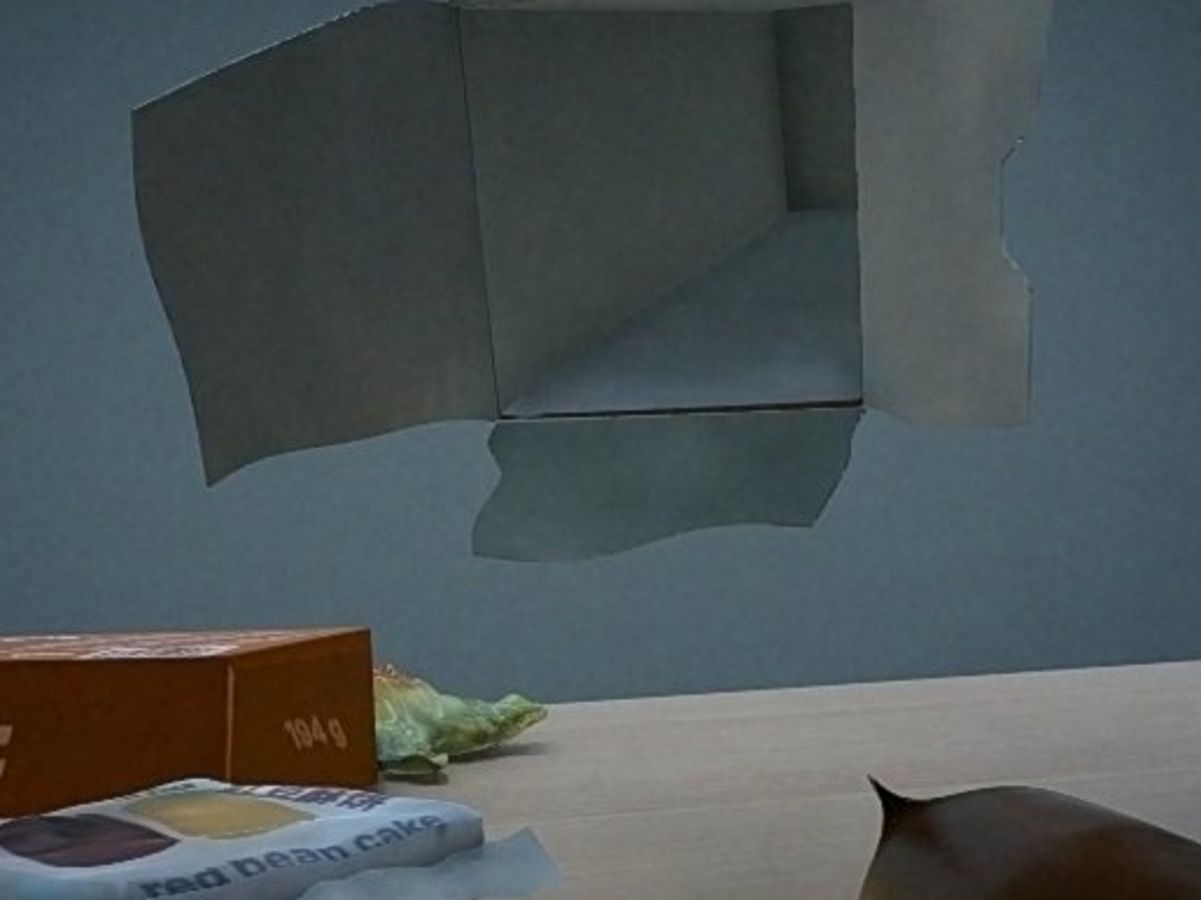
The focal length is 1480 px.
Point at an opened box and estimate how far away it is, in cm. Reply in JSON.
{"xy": [724, 152], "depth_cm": 31.4}
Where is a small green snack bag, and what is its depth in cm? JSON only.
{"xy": [453, 728], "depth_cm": 52.1}
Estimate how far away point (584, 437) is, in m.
0.188
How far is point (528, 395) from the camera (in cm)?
20.0
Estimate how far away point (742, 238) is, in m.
0.330
